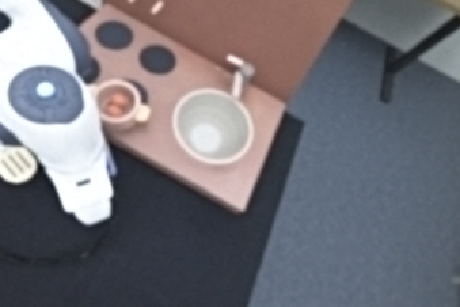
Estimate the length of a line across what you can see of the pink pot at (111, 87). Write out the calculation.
Real size ≈ 10.7 cm
Edge pixels: (110, 80), (129, 127)
Size in pixels = √((129 − 110)² + (127 − 80)²) = 51 px
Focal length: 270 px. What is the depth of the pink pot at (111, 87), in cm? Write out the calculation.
Distance = focal length × real size ÷ size in pixels = 270 × 10.7 ÷ 51 = 56.6 cm
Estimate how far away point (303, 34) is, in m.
0.564
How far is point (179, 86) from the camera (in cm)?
68.9
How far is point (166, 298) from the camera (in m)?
0.519
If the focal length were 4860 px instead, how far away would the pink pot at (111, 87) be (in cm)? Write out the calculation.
Distance = focal length × real size ÷ size in pixels = 4860 × 10.7 ÷ 51 = 1019.6 cm
